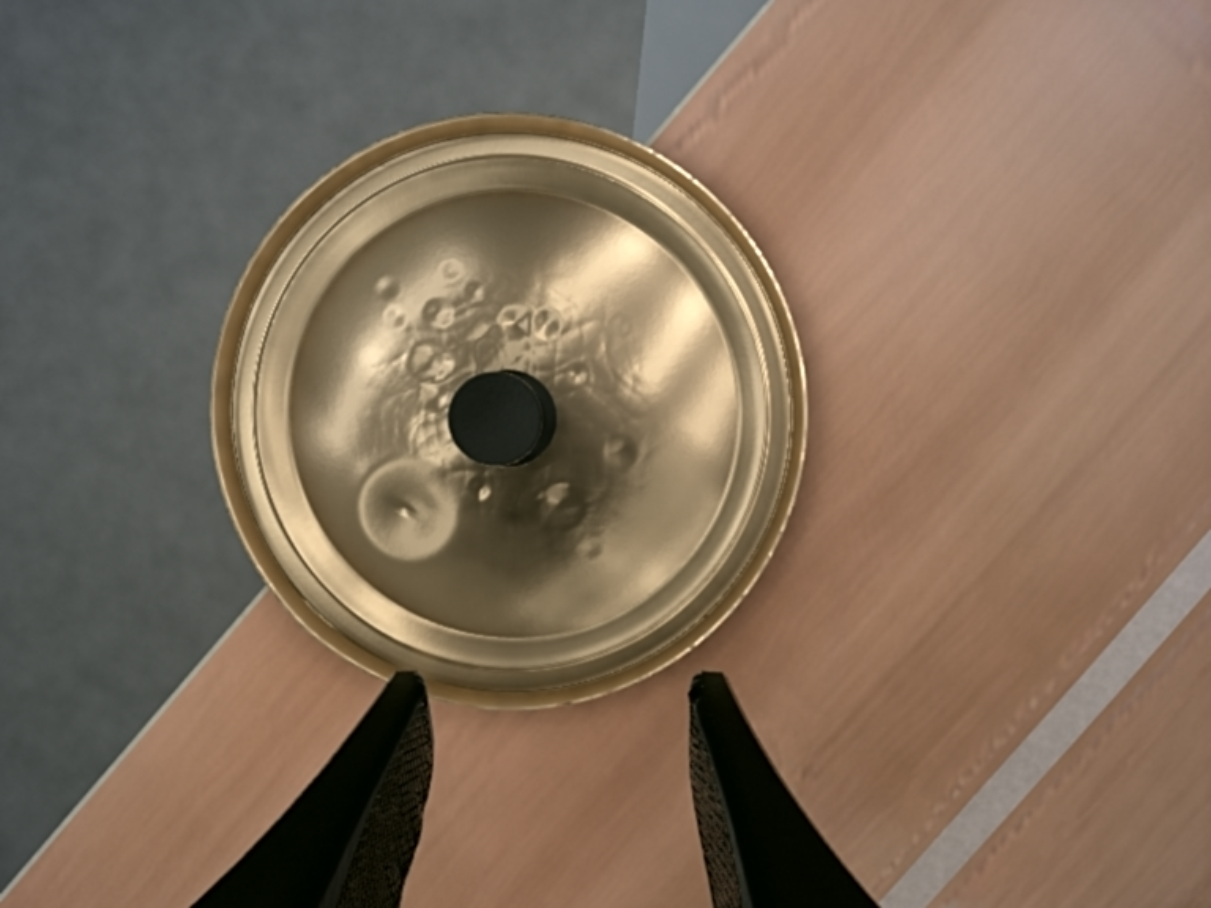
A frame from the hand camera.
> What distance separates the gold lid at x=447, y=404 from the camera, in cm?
18.9
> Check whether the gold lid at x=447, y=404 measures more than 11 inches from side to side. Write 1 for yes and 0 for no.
0
